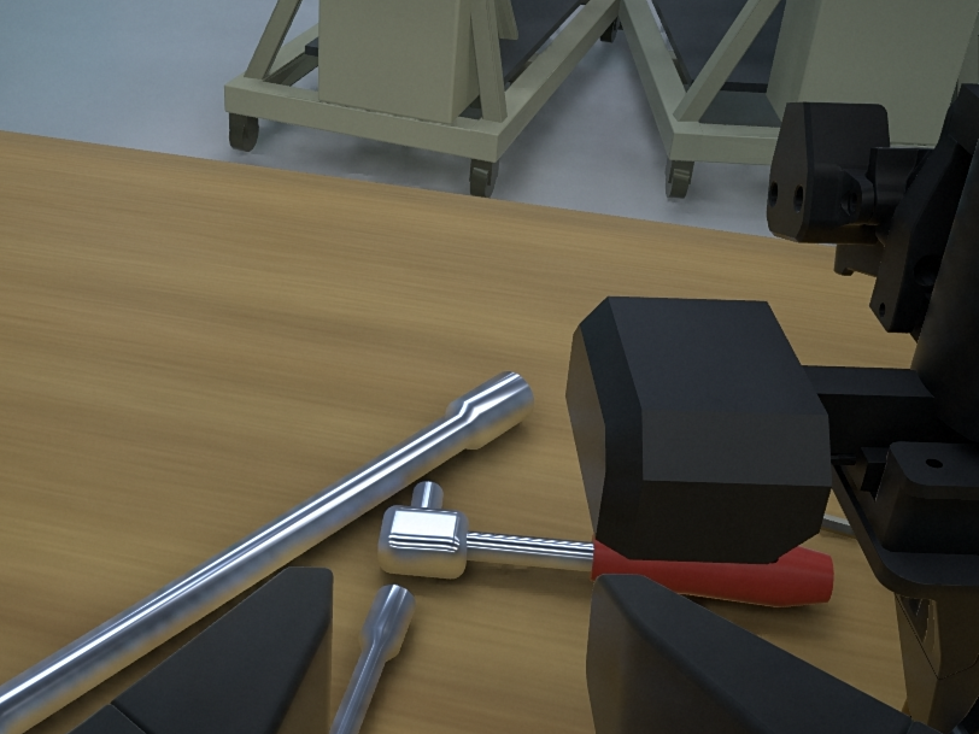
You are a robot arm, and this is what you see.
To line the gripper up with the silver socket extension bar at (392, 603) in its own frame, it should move 0.2 centimetres to the right and 12.9 centimetres down.
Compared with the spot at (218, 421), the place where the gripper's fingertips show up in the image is lower.
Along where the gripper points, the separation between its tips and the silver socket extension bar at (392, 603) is 25.3 centimetres.
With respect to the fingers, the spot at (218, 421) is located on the left.
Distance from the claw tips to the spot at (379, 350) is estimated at 43.3 centimetres.
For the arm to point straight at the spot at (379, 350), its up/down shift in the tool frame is 9.3 centimetres down.
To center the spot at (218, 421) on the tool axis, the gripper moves 6.4 centimetres to the left and 10.7 centimetres down.
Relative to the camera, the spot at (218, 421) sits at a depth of 49.3 centimetres.
